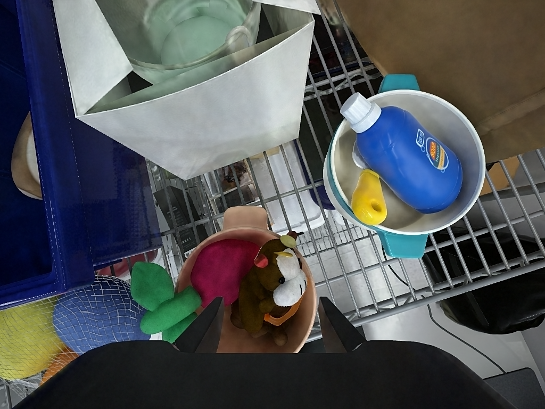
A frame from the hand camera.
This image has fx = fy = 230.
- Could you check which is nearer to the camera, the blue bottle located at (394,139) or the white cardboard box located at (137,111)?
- The white cardboard box
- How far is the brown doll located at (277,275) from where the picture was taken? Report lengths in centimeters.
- About 16.2 centimeters
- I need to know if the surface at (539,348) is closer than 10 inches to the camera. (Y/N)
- N
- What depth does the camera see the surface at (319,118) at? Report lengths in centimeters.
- About 63.7 centimeters
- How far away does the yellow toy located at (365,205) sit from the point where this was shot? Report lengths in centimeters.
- About 16.7 centimeters
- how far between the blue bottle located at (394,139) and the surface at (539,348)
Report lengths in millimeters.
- About 1248 millimeters
